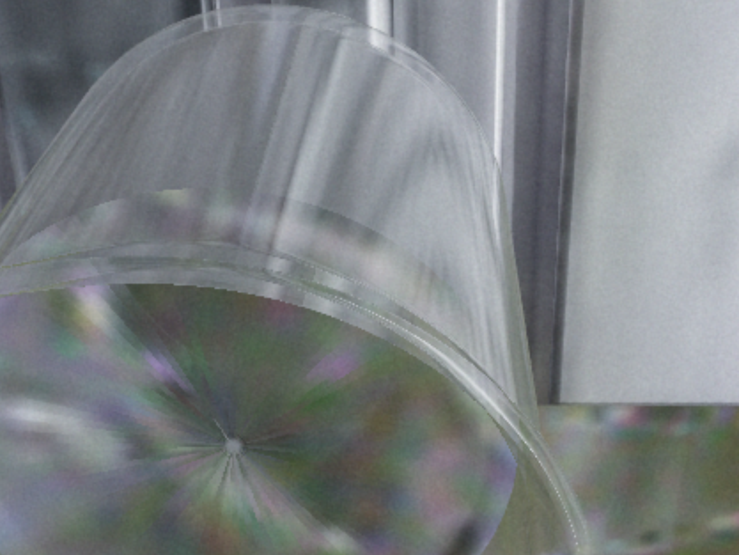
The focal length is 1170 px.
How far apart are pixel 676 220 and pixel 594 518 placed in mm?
56

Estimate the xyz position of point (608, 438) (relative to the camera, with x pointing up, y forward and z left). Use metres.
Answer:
(-0.026, 0.188, -0.039)

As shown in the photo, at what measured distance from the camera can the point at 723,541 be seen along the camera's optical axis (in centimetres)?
19.7

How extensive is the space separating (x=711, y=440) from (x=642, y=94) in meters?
0.061

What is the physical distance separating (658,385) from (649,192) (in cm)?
3.4

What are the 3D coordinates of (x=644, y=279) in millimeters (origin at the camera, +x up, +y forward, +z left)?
(0, 174, -41)

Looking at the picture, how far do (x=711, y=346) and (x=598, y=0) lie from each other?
2.29 inches

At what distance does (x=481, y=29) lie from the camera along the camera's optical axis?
157 millimetres

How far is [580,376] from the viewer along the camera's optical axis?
183 millimetres

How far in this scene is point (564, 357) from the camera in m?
0.181

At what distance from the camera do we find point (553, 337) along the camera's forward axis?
18.2cm

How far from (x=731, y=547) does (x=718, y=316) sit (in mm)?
46

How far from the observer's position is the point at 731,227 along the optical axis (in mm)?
170

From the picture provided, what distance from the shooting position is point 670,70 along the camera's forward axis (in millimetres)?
159

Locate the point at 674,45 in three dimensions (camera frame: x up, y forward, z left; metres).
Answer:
(0.031, 0.157, -0.041)

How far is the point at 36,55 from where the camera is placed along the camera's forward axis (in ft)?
0.530

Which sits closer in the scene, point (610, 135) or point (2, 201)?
point (610, 135)

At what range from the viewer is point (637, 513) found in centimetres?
19.5

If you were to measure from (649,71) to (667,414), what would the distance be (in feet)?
0.187

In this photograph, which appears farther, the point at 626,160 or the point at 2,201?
the point at 2,201

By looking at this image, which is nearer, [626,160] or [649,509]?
[626,160]
